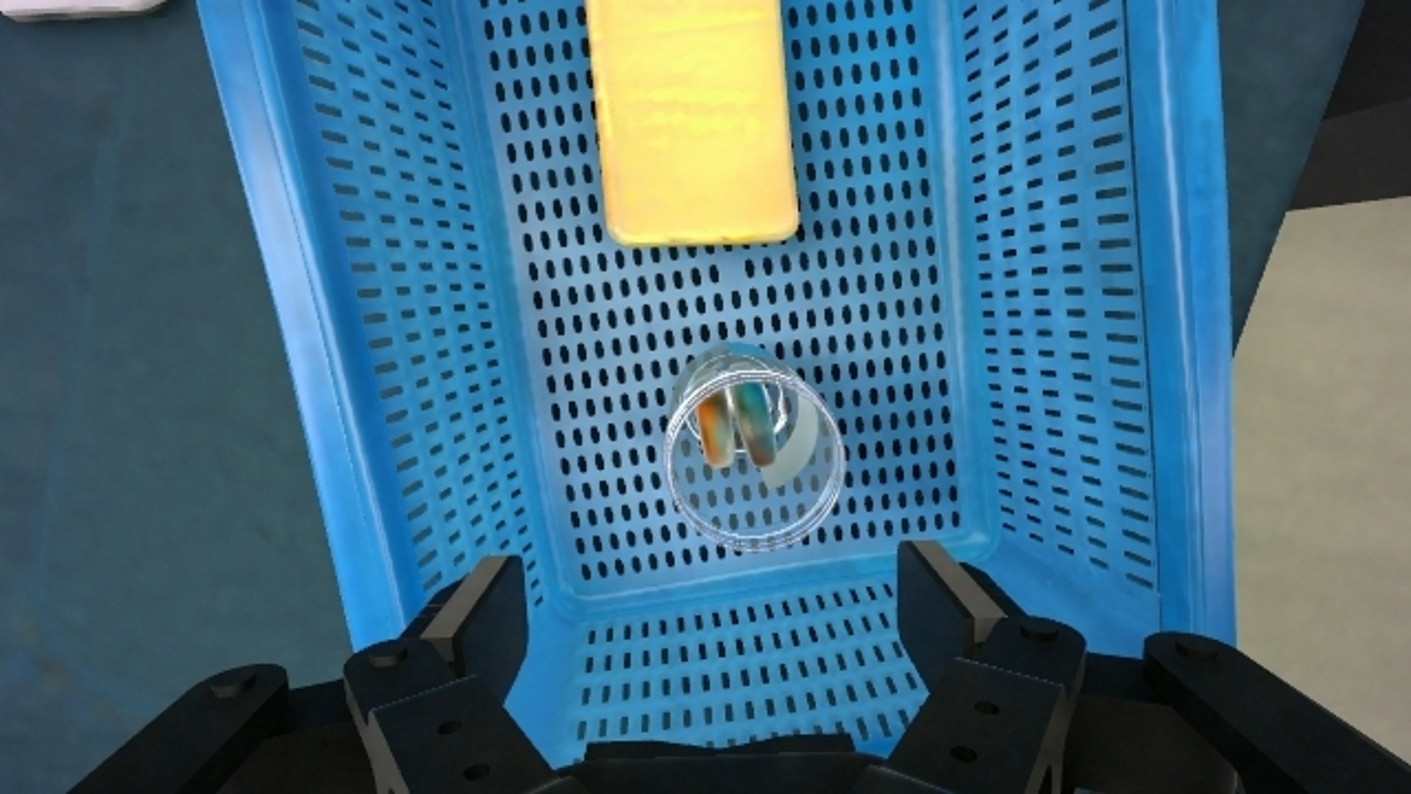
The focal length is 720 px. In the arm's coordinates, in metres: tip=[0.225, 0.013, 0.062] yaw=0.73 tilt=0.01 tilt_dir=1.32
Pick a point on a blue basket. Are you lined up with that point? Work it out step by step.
Blue basket: pixel (1182, 230)
Spot straight below the gripper: (701, 433)
Error right in the image ≈ 0.136 m
Error up in the image ≈ 0.073 m
Image right, in the arm's axes = (cos(yaw), sin(yaw)) = (cos(0.73), sin(0.73)) = (0.745, 0.667)
Image up, in the arm's axes = (-sin(yaw), cos(yaw)) = (-0.667, 0.745)
Move = error right * image right + error up * image up = 0.136 * (0.745, 0.667) + 0.073 * (-0.667, 0.745) = (0.053, 0.145) m
Goal = tip + move = (0.225, 0.013) + (0.053, 0.145) = (0.278, 0.158) m
Distance to move = sqrt(0.053^2 + 0.145^2) = 0.154 m
Lined up (within 0.02 m)? 0.154 >= 0.02, so no
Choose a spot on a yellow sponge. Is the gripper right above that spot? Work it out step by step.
Yellow sponge: pixel (722, 159)
Spot straight below the gripper: (701, 433)
Error right in the image ≈ 0.010 m
Error up in the image ≈ 0.108 m
Image right, in the arm's axes = (cos(yaw), sin(yaw)) = (cos(0.73), sin(0.73)) = (0.745, 0.667)
Image up, in the arm's axes = (-sin(yaw), cos(yaw)) = (-0.667, 0.745)
Move = error right * image right + error up * image up = 0.010 * (0.745, 0.667) + 0.108 * (-0.667, 0.745) = (-0.065, 0.087) m
Goal = tip + move = (0.225, 0.013) + (-0.065, 0.087) = (0.160, 0.100) m
Distance to move = sqrt((-0.065)^2 + 0.087^2) = 0.109 m
Lined up (within 0.02 m)? 0.109 >= 0.02, so no
